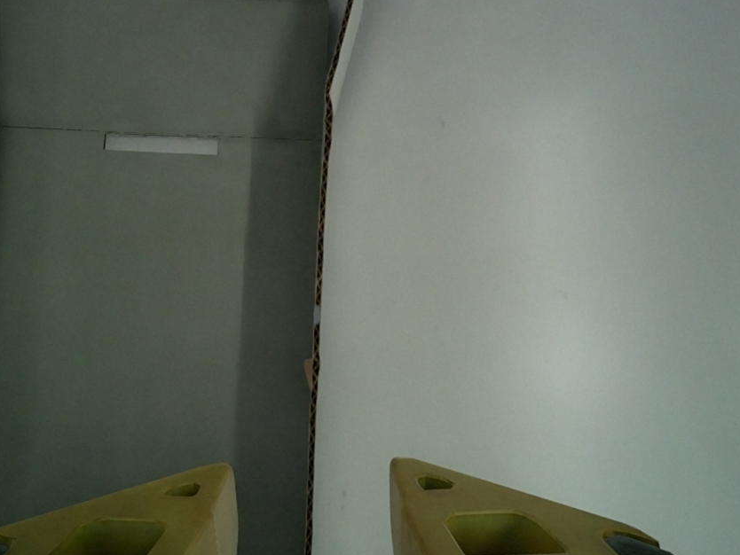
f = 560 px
### Is point (11, 510) positioned to the left or right of the gripper in this frame?
left

### Does point (205, 34) appear on the right-hand side relative to the gripper?
No.

### How much farther forward along the gripper's axis is point (205, 34) than the fingertips (inches)? Number only.
4.5

### How far should the hand move laterally to line up with point (479, 345) (inches)? Number only. Positive means right.
2.0

### Work out how far point (479, 345) is from the camera's viewpoint. Give it in inches. Number only.
6.6

